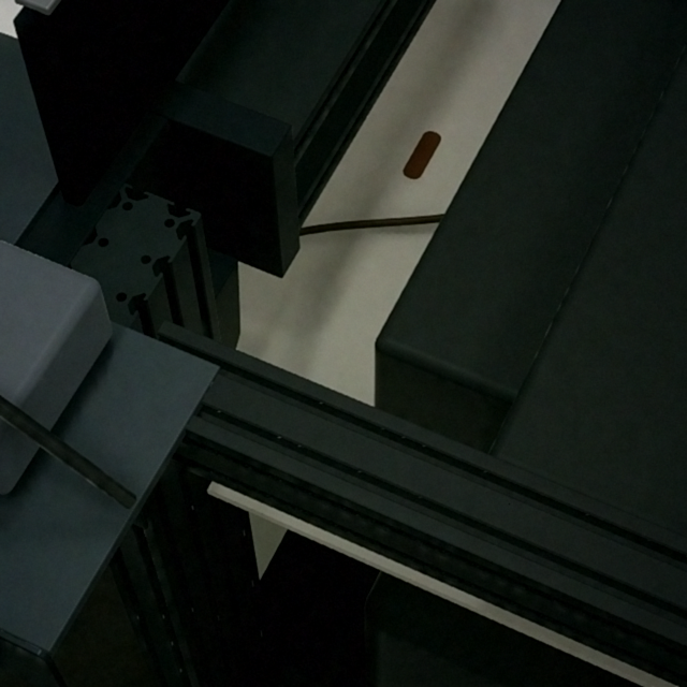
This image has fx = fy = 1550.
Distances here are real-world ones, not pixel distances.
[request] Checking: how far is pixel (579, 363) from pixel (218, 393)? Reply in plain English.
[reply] The straight-line distance between pixel (579, 363) and pixel (218, 393) is 0.166m.
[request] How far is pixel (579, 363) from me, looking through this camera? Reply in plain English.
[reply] From the lens, pixel (579, 363) is about 0.668m away.
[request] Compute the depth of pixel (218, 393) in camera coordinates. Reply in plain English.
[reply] The camera is separated from pixel (218, 393) by 0.596m.
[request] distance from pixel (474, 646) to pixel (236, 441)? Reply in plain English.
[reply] The real-world distance between pixel (474, 646) and pixel (236, 441) is approximately 0.379m.
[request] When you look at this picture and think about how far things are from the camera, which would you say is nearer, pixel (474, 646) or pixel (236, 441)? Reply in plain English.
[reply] Of pixel (474, 646) and pixel (236, 441), the lower depth value goes to pixel (236, 441).
